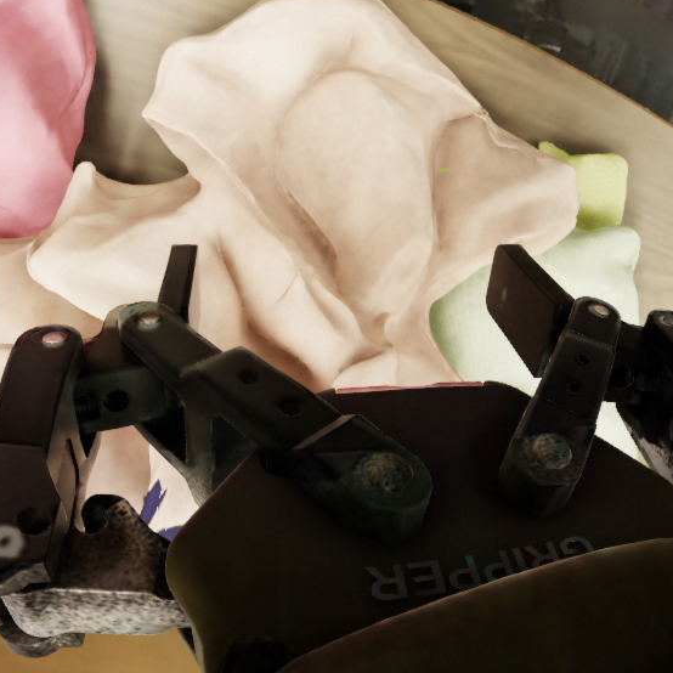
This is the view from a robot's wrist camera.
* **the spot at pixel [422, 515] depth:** 7.5 cm
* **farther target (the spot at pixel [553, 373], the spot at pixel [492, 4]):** The spot at pixel [492, 4]
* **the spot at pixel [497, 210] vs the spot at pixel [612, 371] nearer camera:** The spot at pixel [612, 371]
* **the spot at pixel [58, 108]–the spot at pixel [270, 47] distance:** 8.2 cm
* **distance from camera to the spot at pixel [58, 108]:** 18.1 cm
